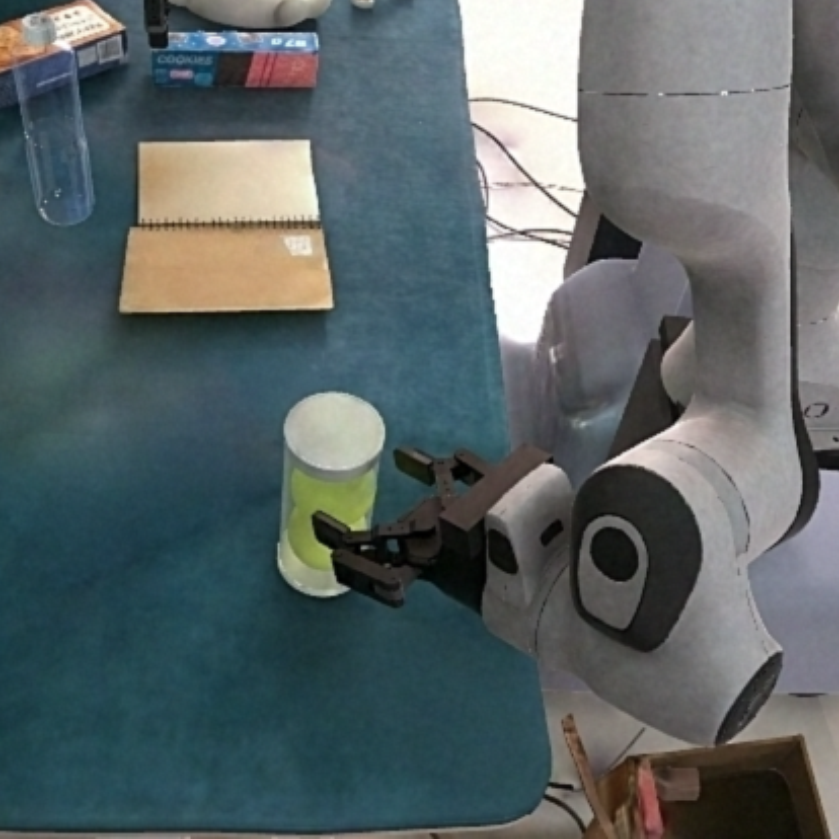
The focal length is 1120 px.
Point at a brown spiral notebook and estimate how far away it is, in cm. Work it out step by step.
Location: (232, 221)
Endpoints: (130, 227), (320, 224)
Size in the image = sqrt((320 - 130)**2 + (227 - 224)**2) = 190 px
Physical size ~ 21.1 cm
Distance = focal length * physical size / size in the image = 1120 * 21.1 / 190 = 124.4 cm
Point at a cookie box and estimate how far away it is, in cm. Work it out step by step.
Location: (203, 67)
Endpoints: (151, 59), (317, 59)
Size in the image = 317 - 151 = 166 px
Physical size ~ 20.8 cm
Distance = focal length * physical size / size in the image = 1120 * 20.8 / 166 = 140.3 cm
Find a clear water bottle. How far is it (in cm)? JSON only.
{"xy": [63, 185], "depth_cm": 119.3}
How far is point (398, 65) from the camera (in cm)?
151.3
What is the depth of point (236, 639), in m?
0.910
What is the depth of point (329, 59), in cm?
151.1
